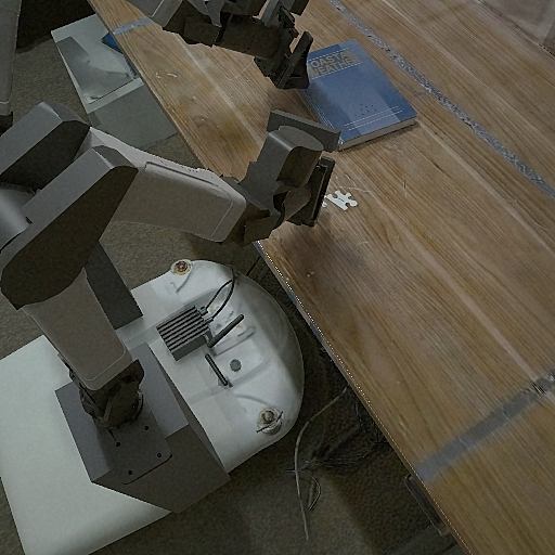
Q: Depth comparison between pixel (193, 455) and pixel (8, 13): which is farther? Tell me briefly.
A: The farther one is pixel (193, 455).
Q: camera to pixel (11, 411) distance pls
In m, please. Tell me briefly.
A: Its depth is about 1.26 m.
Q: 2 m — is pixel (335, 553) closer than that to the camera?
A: yes
